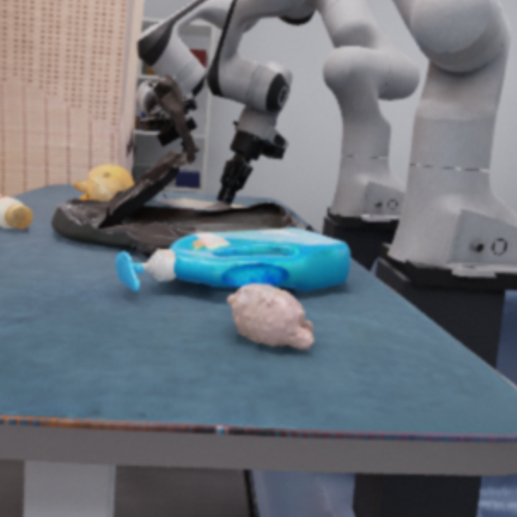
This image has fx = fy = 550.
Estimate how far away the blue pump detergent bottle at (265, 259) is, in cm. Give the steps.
Actual size ≈ 21.4 cm
Endpoints: (175, 259), (349, 259)
Size in pixels = 349 - 175 = 174 px
Depth = focal length · actual size / size in pixels = 550 · 21.4 / 174 = 67.6 cm
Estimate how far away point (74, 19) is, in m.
1.68
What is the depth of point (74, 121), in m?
1.71
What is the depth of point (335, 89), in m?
1.23
